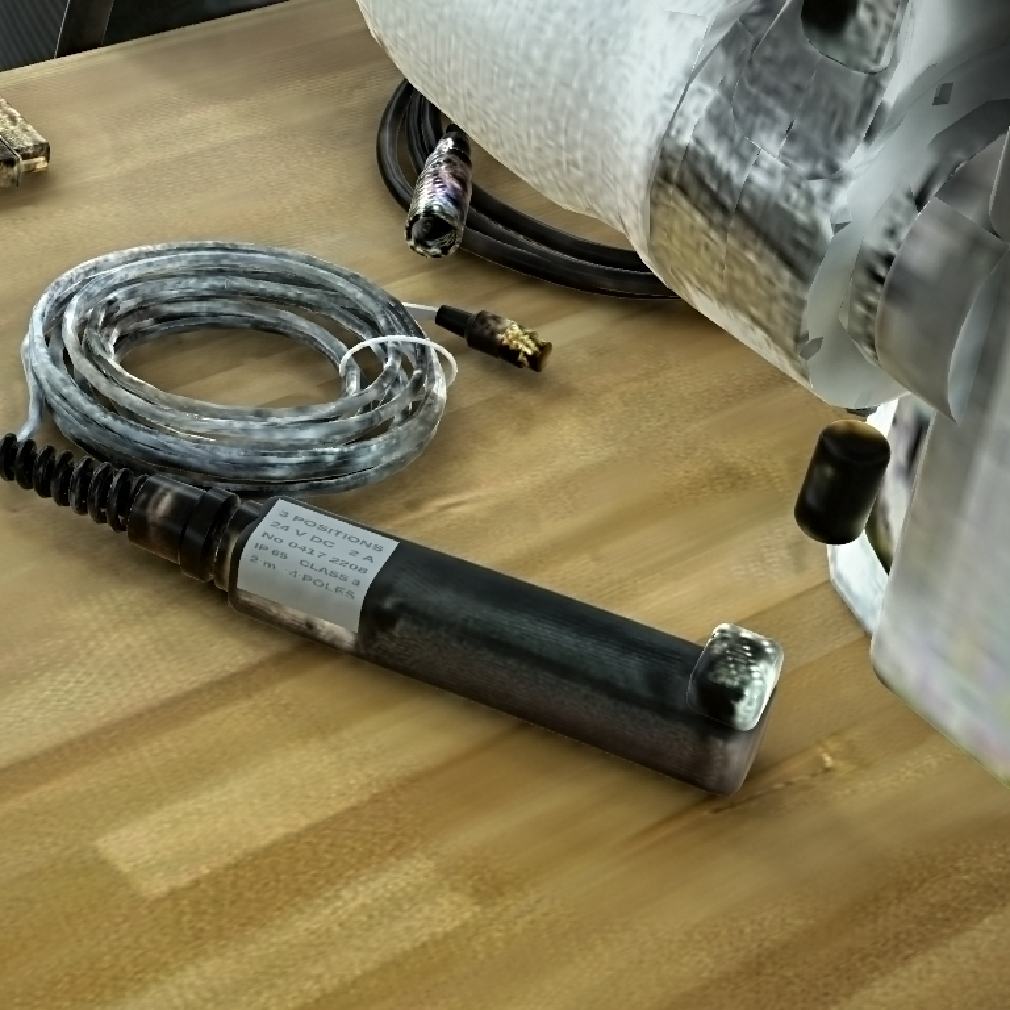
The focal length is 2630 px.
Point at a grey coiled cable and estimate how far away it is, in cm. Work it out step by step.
Position in the image: (316, 446)
Endpoints: (29, 326), (443, 410)
Span in pixels = √((443 − 29)² + (410 − 326)²) = 422 px
True span ≈ 14.6 cm
Depth = focal length × true span ÷ span in pixels = 2630 × 14.6 ÷ 422 = 91.0 cm
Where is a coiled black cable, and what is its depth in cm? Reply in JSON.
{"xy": [445, 183], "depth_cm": 101.2}
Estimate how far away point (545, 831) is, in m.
0.771
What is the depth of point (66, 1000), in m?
0.698
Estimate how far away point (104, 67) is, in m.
1.116
